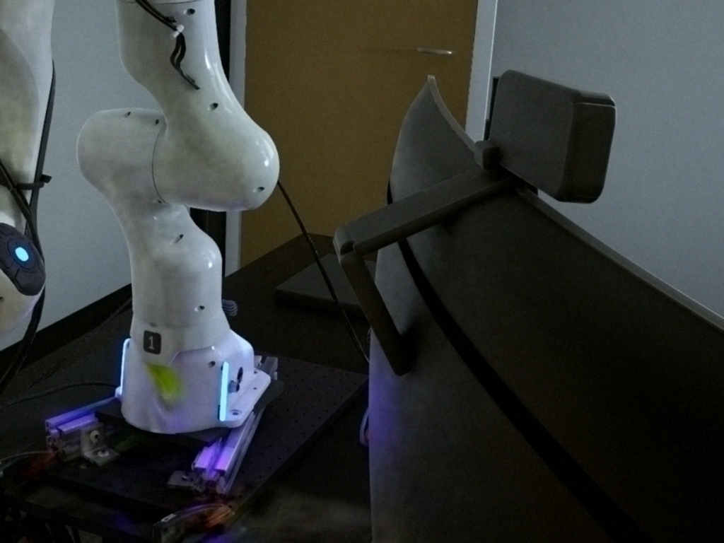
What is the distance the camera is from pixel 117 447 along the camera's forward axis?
1.291 m

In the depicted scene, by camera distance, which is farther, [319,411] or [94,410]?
[319,411]

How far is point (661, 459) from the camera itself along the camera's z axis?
0.718ft

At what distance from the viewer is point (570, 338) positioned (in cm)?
26.7

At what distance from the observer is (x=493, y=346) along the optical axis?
0.311 meters

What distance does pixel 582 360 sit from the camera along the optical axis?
25.8 cm

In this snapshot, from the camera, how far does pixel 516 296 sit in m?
0.303

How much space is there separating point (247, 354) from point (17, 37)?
0.573 meters

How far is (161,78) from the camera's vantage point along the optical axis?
109.2cm

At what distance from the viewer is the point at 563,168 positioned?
32.0 centimetres

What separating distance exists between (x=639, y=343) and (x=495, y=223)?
115mm

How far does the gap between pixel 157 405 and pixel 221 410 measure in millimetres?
80

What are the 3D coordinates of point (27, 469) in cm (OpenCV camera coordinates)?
(-41.1, 24.2, 121.6)

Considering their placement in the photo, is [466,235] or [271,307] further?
[271,307]

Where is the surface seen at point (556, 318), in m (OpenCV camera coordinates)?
(0.055, 0.013, 0.278)

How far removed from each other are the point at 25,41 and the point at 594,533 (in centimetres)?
80.5

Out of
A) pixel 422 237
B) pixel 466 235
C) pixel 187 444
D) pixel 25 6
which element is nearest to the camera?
pixel 466 235
